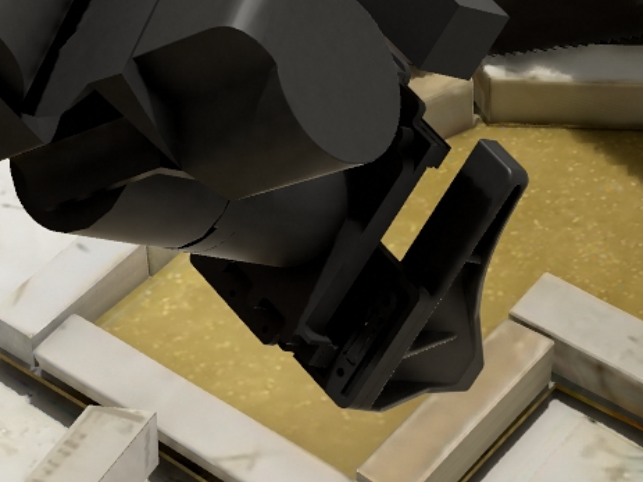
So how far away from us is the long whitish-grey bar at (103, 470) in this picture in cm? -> 157 cm
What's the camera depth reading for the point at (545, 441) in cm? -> 164 cm
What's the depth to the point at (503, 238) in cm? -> 171 cm
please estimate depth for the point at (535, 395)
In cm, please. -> 164 cm
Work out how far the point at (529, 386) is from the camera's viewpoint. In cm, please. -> 163 cm
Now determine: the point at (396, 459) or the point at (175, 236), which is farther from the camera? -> the point at (396, 459)
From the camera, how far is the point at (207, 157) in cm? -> 124 cm
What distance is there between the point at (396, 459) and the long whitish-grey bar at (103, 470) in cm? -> 11 cm
